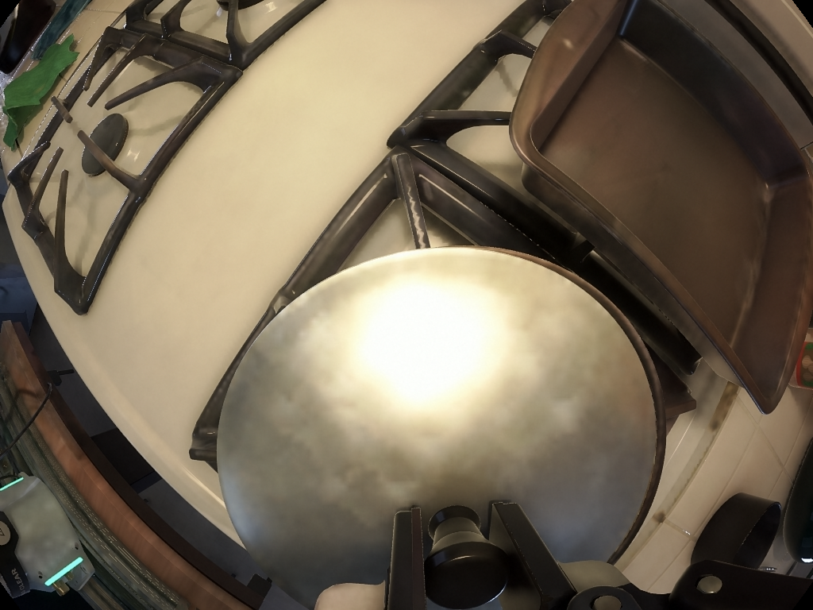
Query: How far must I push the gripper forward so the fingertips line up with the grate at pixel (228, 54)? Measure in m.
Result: Approximately 0.101 metres.
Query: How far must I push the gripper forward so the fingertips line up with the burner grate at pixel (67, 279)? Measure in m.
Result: Approximately 0.089 metres.
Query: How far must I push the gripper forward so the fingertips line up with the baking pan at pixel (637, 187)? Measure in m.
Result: Approximately 0.076 metres.
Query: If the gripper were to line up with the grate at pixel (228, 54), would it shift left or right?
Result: Left.
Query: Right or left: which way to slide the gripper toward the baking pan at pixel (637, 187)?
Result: Right.
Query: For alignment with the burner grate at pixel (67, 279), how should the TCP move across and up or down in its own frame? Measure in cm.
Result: 27.6 centimetres left, then 8.6 centimetres up.
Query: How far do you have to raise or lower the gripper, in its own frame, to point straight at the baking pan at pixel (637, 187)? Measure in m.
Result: 0.134 metres up.
